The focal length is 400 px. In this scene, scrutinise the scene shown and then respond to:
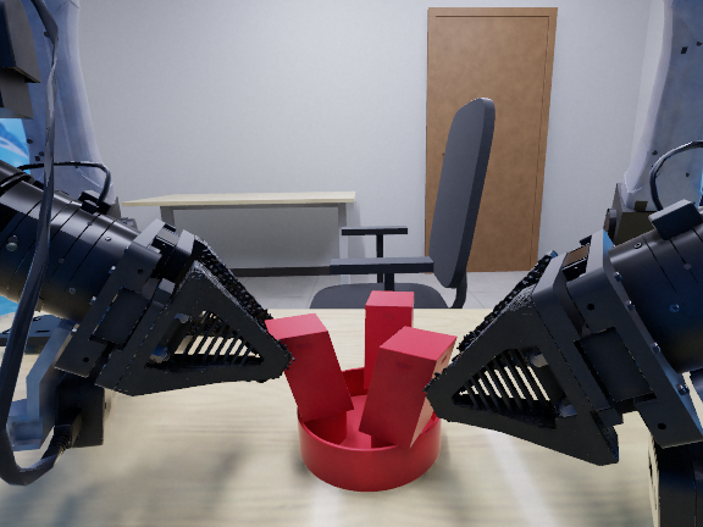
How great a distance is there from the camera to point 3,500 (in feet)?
0.837

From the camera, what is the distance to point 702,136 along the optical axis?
1.075ft

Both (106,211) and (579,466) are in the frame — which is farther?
(579,466)

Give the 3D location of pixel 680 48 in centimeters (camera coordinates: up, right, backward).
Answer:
(17.0, 26.1, -29.9)

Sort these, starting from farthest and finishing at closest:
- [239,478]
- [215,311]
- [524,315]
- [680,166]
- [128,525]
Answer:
[680,166], [239,478], [128,525], [215,311], [524,315]

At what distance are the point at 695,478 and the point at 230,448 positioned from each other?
264 millimetres

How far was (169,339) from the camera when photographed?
19.5cm

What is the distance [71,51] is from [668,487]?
0.513m

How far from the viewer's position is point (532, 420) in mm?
159

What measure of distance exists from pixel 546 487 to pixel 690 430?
142 millimetres

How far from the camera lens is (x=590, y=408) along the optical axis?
0.443 feet

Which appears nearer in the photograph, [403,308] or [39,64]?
[403,308]

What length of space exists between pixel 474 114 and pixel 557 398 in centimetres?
110.6

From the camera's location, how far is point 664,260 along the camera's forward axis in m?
0.140

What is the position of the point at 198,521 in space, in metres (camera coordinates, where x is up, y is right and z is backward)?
(-0.144, -0.084, -0.230)

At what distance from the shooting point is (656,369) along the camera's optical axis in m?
0.123

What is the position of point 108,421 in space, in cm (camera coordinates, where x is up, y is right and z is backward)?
(-9.2, -14.0, -24.4)

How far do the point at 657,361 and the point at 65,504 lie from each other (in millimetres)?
315

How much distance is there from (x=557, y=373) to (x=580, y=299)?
0.094 feet

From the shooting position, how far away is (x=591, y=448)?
5.44 inches

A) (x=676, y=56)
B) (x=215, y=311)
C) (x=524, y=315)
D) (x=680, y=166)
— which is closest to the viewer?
(x=524, y=315)

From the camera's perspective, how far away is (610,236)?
0.425 m

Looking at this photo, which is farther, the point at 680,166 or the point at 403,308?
the point at 680,166
